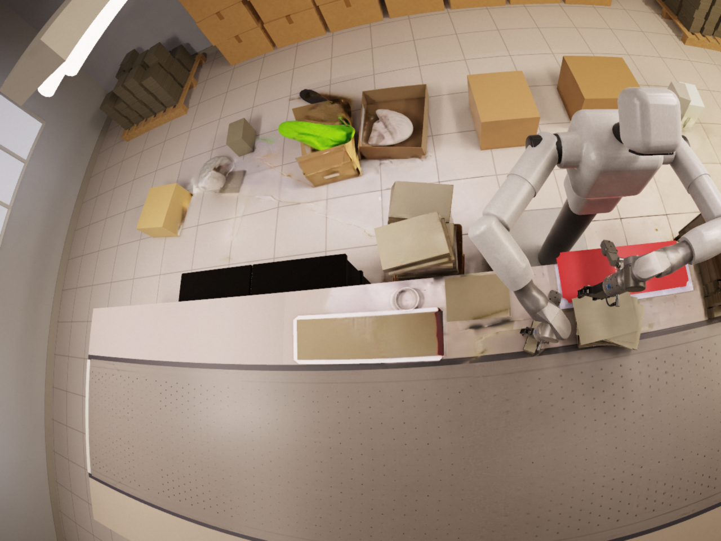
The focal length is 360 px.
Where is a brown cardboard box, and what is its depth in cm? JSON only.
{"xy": [343, 167], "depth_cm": 237.0}
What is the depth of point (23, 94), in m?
0.241
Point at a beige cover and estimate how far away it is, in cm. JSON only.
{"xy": [375, 343], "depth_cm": 126.2}
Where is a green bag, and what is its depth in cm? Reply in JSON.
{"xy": [317, 136], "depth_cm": 220.5}
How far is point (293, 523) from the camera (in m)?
1.137
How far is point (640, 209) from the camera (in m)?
1.813
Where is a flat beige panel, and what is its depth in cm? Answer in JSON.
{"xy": [488, 291], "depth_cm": 120.4}
